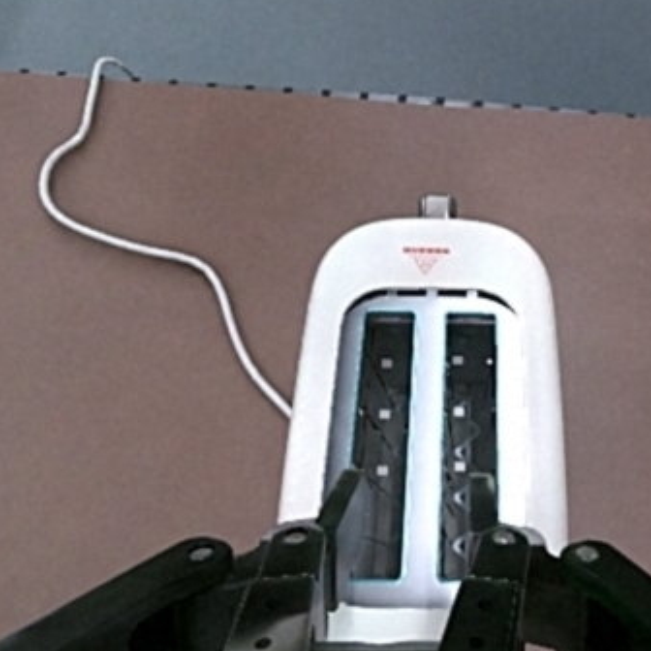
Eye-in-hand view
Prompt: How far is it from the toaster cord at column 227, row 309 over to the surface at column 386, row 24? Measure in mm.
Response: roughly 1668 mm

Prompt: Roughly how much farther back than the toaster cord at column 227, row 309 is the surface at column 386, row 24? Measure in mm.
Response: About 1319 mm further away.

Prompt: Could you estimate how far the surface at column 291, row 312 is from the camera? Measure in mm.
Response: 459 mm, roughly.

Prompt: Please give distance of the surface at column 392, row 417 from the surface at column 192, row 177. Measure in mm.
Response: It comes to 326 mm.

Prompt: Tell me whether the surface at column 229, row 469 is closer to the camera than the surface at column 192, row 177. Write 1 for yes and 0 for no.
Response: 1

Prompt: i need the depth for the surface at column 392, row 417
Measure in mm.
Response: Somewhere near 352 mm.

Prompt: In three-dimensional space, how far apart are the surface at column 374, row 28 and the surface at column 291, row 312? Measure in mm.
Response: 1653 mm

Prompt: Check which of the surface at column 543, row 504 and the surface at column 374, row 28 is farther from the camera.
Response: The surface at column 374, row 28, it's more distant.

